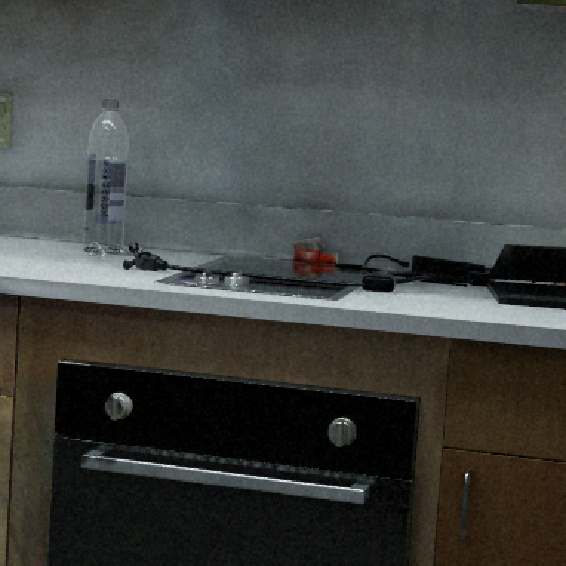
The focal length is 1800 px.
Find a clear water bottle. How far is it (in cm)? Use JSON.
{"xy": [110, 191], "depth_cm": 341.3}
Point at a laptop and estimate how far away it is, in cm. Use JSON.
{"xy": [554, 270], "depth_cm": 310.9}
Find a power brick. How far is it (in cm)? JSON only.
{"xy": [455, 277], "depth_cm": 324.6}
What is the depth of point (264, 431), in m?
2.90
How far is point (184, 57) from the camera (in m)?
3.54
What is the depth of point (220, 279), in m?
3.09
